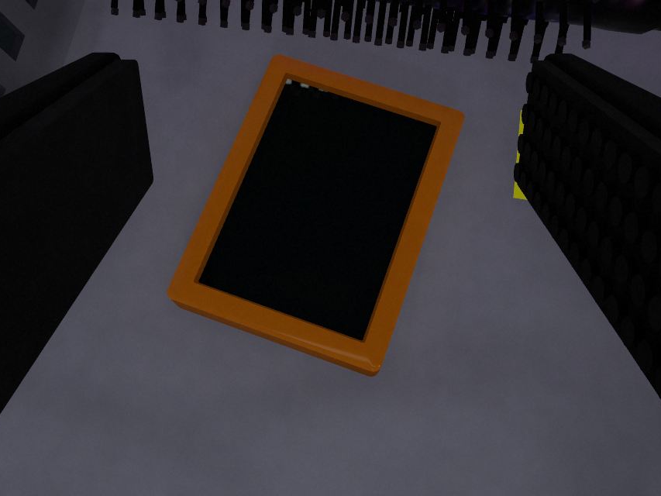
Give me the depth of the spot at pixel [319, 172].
4.9 inches
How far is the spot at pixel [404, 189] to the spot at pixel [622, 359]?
2.0 inches
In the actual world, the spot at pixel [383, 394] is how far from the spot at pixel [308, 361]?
0.6 inches
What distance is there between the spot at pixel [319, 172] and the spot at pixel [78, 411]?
2.4 inches
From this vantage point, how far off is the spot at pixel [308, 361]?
4.7 inches
